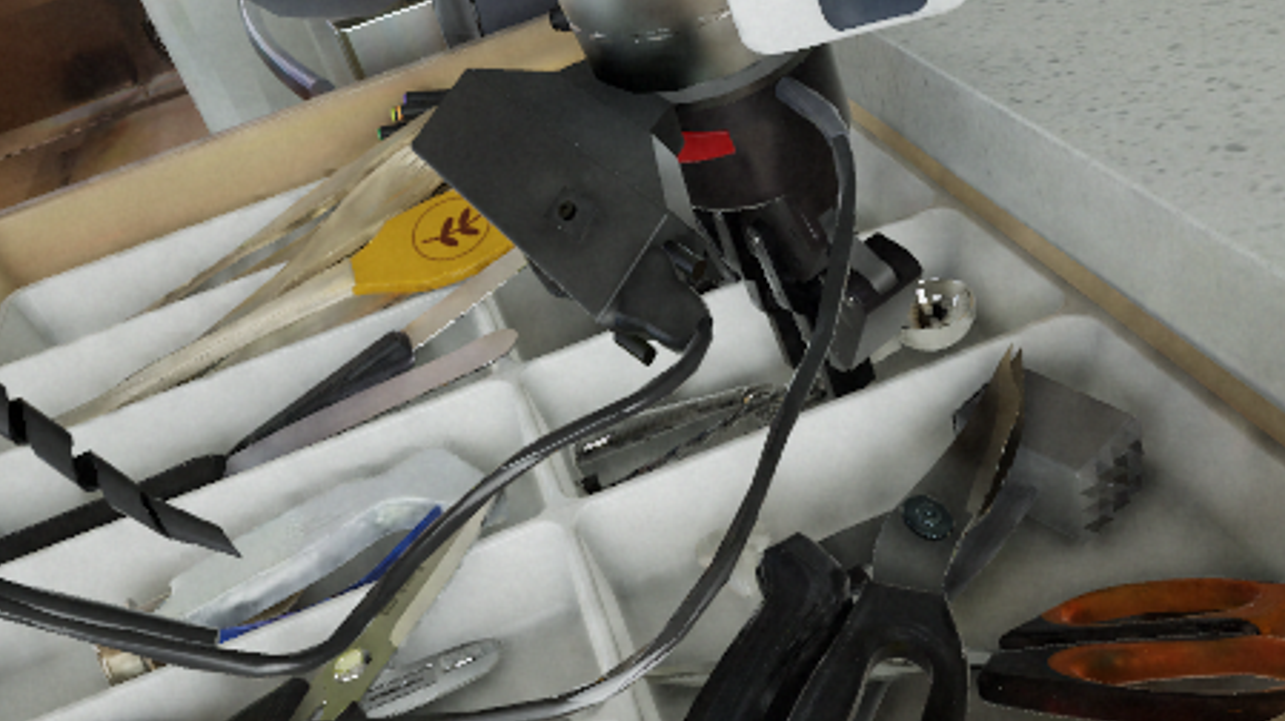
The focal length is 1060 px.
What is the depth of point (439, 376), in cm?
48.9
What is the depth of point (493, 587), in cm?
40.4
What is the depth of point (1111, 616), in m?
0.357
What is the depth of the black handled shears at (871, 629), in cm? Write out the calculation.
Real span ≈ 7.0 cm
Endpoints: (756, 571), (970, 679)
Span in the image = √((970 − 756)² + (679 − 571)²) = 240 px
Distance from the camera = focal length × real span ÷ span in the image = 1060 × 7.0 ÷ 240 = 30.9 cm
